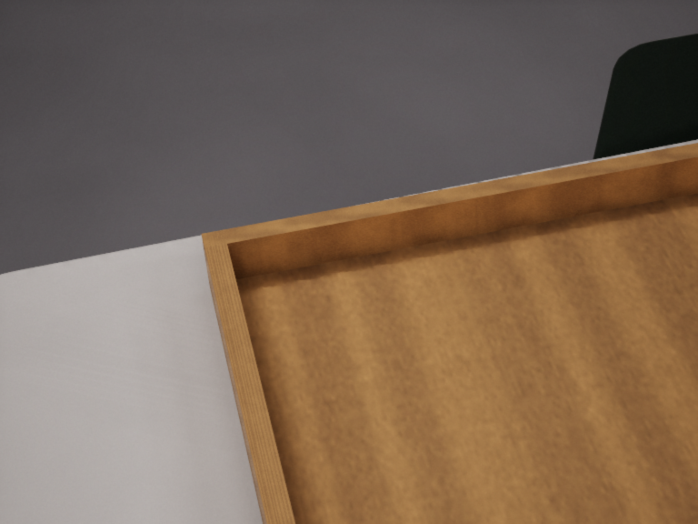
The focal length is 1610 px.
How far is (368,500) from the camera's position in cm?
49.0

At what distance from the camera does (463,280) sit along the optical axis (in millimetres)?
565

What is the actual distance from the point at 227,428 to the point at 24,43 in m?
1.720

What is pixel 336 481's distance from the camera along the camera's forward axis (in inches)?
19.57

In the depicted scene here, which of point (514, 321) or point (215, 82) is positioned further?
point (215, 82)

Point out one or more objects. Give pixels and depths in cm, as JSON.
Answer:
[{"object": "wooden tray wall", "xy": [239, 341], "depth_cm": 52.3}]

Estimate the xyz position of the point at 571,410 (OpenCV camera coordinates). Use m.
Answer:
(0.071, 0.047, 0.514)

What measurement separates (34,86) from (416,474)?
1.671m

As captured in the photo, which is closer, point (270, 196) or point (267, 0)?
point (270, 196)

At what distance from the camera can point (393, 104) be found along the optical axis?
2.014 metres

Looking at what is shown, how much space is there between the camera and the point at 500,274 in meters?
0.566

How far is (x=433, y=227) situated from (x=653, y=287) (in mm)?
81

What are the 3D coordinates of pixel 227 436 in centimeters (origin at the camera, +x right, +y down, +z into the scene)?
(-4.0, 5.7, 52.6)

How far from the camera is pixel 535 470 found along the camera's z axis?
0.495 m

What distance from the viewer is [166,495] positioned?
50.8cm

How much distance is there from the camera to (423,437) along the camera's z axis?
50.9 cm

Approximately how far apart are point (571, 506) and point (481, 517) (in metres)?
0.027

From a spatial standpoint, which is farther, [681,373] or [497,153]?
[497,153]
